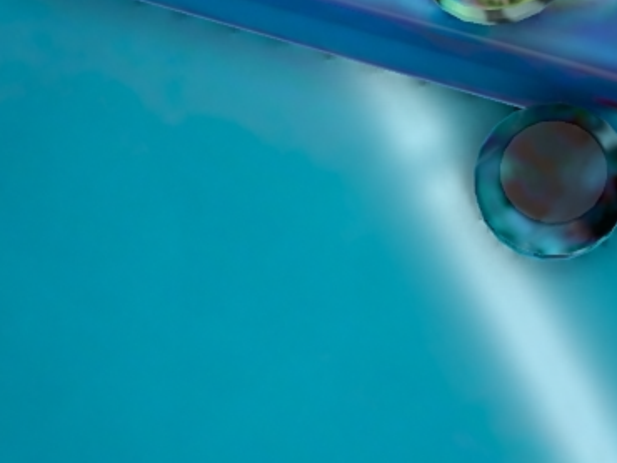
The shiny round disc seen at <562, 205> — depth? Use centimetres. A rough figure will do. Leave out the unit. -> 12
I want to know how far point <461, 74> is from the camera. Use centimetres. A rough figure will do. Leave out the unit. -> 13
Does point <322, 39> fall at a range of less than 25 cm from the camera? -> yes
